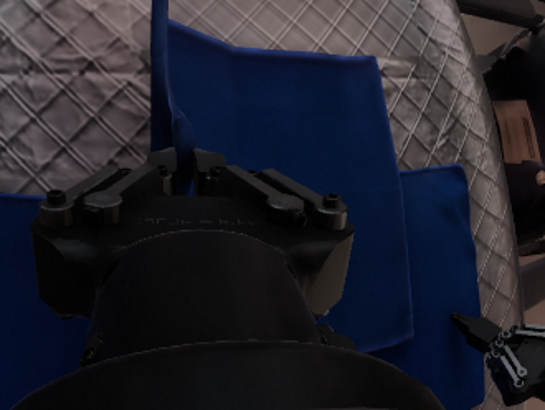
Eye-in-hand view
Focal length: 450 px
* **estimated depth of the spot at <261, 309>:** 7.2 centimeters
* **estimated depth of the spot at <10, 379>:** 28.6 centimeters
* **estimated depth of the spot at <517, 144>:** 74.3 centimeters
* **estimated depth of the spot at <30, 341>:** 29.7 centimeters
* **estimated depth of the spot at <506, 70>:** 82.2 centimeters
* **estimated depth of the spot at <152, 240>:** 9.2 centimeters
